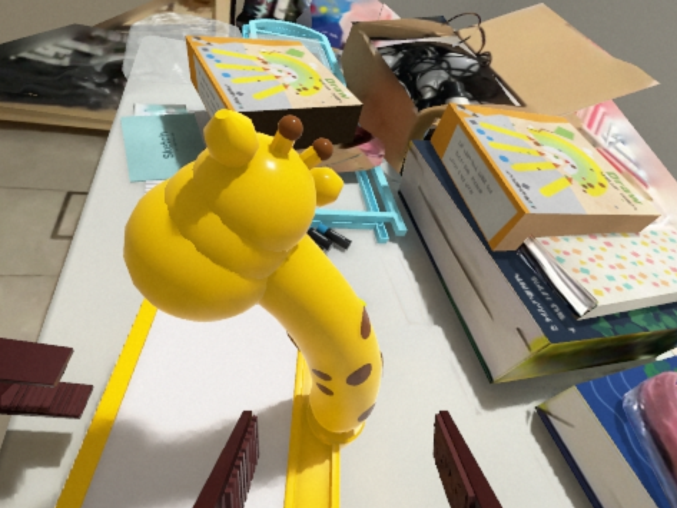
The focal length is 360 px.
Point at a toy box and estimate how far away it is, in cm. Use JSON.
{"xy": [518, 195], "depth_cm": 37.0}
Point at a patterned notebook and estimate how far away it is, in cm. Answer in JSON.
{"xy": [660, 256], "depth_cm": 42.1}
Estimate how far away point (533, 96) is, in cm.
59.4
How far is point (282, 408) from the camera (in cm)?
25.0
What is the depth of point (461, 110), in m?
0.467
